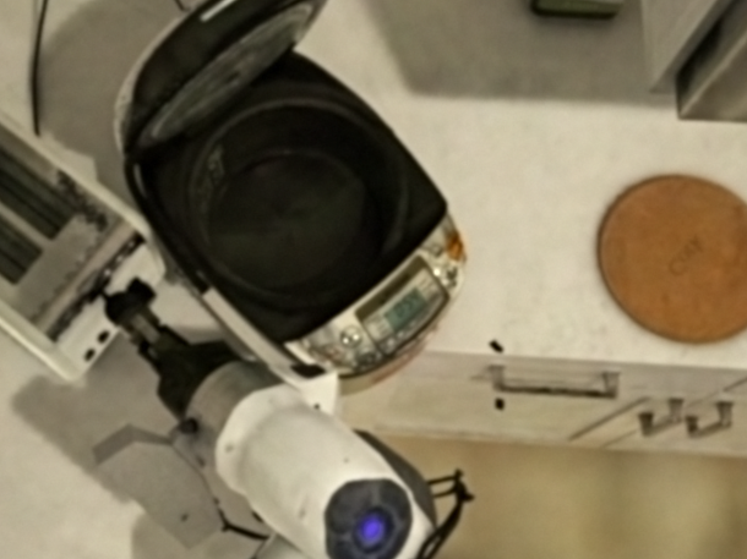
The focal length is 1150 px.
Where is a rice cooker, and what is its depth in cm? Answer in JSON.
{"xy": [202, 93], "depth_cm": 99.6}
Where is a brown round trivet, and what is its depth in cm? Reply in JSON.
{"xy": [719, 267], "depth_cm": 121.3}
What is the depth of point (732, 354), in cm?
118.7
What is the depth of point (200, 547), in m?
1.133
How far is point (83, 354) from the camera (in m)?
1.132
